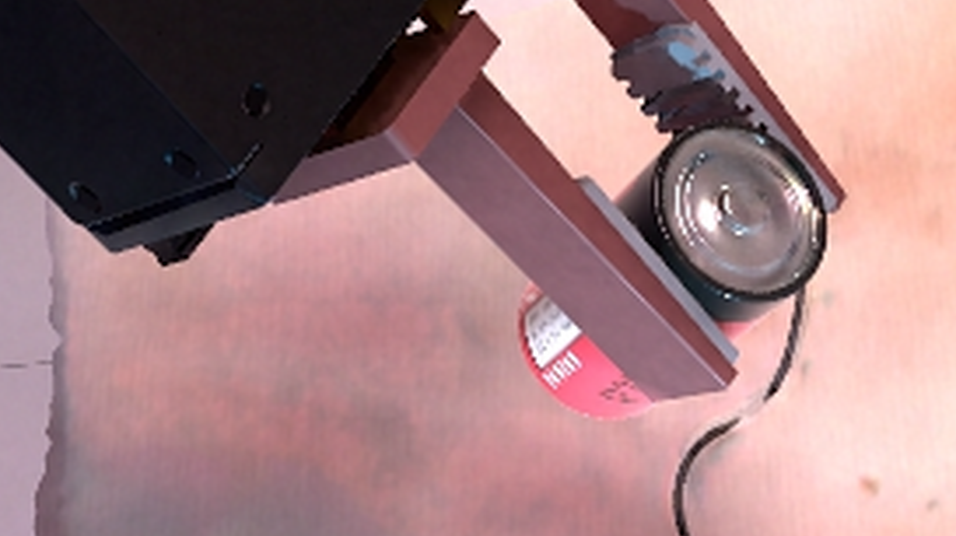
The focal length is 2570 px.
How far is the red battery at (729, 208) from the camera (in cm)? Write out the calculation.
Physical span ~ 3.1 cm
Edges: (671, 140), (799, 290)
Span in the image = sqrt((799 - 671)**2 + (290 - 140)**2) = 197 px
Depth = focal length * physical span / span in the image = 2570 * 3.1 / 197 = 40.4 cm
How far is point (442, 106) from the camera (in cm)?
36.7
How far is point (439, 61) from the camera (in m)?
0.367
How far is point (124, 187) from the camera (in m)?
0.358
